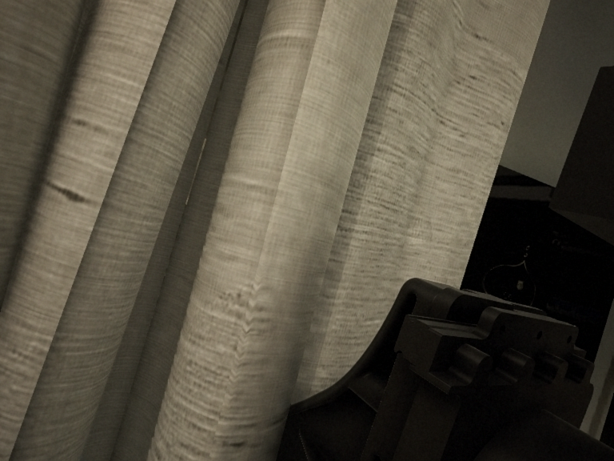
i need the depth for the surface at (x=271, y=107)
Answer in inches. Just the number.

5.3

i need the depth for the surface at (x=67, y=364)
Answer in inches. Just the number.

4.8

Is the surface at (x=209, y=446) further away from the camera than the surface at (x=532, y=120)? Return a boolean.

false

distance camera the surface at (x=339, y=392)
Answer in inches. Just the number.

5.5

